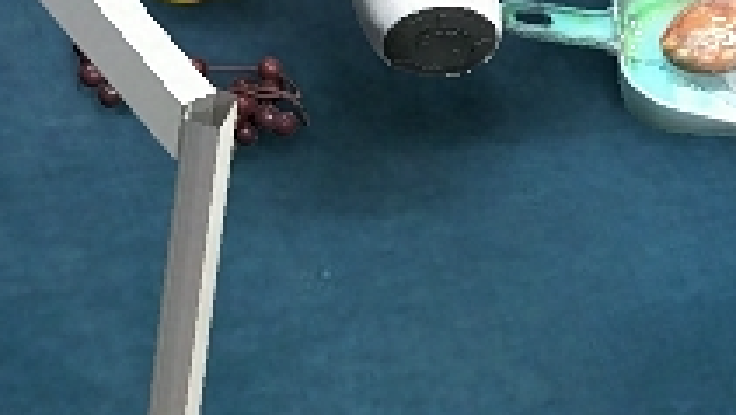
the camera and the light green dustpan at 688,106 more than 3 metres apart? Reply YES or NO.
YES.
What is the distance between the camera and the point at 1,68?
4.43 metres from the camera.
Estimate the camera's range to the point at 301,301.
Around 4.31 metres.
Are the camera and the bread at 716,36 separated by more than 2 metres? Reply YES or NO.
YES.
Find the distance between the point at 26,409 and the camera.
About 4.23 metres from the camera.
